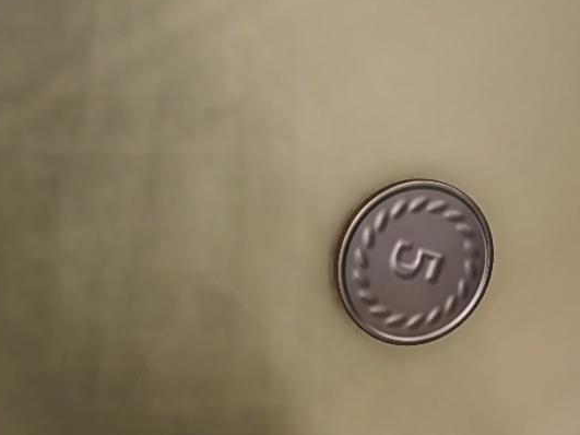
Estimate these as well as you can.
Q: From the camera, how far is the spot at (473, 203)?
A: 15.1 cm
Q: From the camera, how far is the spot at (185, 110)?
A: 13.9 cm
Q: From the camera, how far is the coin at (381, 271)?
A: 14.9 cm
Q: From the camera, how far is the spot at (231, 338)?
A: 14.6 cm
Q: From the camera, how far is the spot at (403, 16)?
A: 14.6 cm
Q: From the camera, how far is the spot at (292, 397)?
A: 15.1 cm
